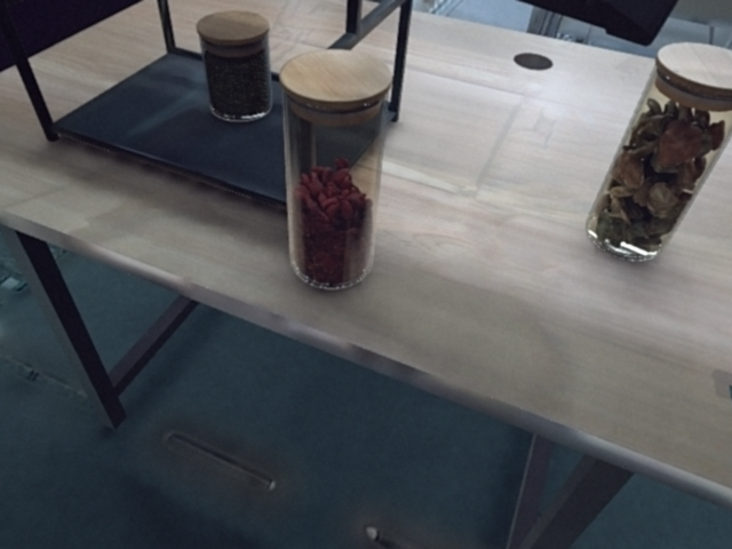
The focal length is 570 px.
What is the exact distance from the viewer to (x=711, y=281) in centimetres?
46.3

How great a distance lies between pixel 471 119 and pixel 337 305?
0.309 meters

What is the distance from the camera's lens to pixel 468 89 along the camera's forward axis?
66.9cm

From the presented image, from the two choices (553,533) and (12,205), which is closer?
(12,205)

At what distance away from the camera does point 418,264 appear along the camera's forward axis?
17.99 inches

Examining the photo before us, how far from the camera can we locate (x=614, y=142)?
0.604 m

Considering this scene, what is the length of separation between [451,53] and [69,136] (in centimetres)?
46.9

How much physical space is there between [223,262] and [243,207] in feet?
0.228

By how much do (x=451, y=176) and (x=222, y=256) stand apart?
231 millimetres

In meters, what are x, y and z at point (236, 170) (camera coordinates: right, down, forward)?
(-0.118, -0.094, 0.511)

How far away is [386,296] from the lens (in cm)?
43.0

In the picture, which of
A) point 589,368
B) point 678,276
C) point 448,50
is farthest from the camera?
point 448,50

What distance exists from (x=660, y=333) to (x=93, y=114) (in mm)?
550

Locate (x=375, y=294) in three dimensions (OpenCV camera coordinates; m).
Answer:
(0.007, 0.015, 0.431)

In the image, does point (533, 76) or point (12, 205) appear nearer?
point (12, 205)

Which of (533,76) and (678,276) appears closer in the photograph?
(678,276)

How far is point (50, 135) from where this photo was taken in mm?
543

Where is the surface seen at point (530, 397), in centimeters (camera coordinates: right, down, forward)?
(10.7, 8.0, 37.5)

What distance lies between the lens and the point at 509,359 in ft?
1.299

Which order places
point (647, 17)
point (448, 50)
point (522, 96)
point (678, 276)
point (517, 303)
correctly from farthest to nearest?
point (448, 50) → point (522, 96) → point (678, 276) → point (517, 303) → point (647, 17)

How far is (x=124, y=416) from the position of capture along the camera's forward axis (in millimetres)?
973

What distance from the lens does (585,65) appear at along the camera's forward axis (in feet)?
2.394

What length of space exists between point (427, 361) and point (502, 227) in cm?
16.5
